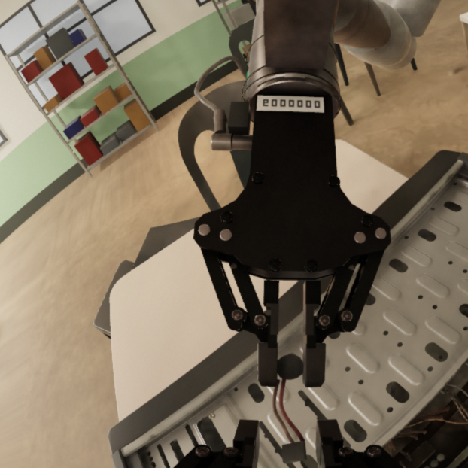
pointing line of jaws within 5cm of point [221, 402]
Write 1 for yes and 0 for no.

0

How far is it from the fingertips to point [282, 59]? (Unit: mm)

180mm

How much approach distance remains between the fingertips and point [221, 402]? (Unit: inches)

4.3in

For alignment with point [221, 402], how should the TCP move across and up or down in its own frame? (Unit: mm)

left: 49mm, down: 45mm

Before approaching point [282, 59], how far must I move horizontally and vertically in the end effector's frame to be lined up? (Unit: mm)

left: 3mm, up: 177mm

